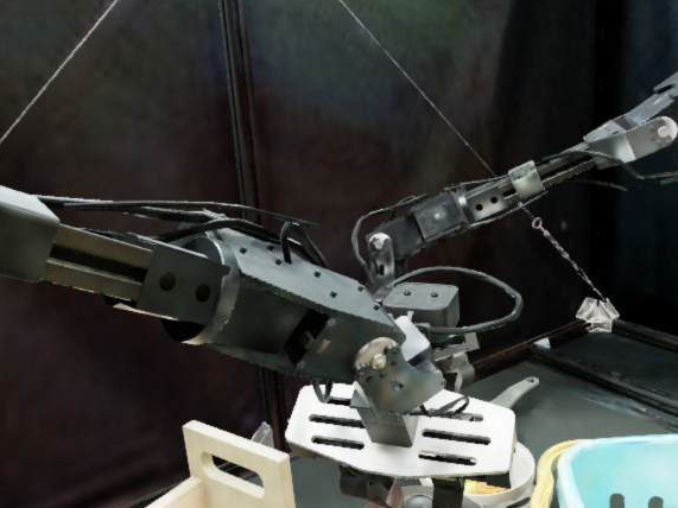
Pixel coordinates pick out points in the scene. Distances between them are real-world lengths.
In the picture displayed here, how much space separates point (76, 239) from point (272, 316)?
9.8 centimetres

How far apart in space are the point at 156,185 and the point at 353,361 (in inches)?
16.16

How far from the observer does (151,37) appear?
0.66 meters

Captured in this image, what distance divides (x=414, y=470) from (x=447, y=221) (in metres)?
0.32

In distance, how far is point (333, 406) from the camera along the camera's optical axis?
46.8cm

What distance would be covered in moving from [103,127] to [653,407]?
0.73 metres

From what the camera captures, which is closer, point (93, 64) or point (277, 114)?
point (93, 64)

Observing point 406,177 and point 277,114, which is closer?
point 277,114

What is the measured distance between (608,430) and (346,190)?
0.43m

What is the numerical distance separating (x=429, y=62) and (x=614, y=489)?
536 millimetres

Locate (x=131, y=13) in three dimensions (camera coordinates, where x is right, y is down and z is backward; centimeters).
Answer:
(-19.5, -22.6, -64.3)

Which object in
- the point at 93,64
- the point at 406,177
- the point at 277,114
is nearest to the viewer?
the point at 93,64

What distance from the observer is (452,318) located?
1.565 ft

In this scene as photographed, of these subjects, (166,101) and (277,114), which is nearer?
(166,101)

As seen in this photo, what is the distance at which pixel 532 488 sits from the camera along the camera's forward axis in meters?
0.64

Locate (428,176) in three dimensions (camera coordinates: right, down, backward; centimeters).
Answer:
(11.7, -10.2, -88.1)

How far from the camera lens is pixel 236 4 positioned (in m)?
0.68

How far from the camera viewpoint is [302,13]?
740mm

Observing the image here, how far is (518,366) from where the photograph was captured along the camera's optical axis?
1.01 meters

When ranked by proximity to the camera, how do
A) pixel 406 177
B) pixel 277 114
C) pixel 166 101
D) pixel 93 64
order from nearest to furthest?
pixel 93 64
pixel 166 101
pixel 277 114
pixel 406 177

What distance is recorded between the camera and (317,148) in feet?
2.56

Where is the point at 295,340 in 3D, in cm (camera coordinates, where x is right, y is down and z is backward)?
(-2.1, 4.1, -32.9)

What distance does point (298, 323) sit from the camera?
0.33 meters
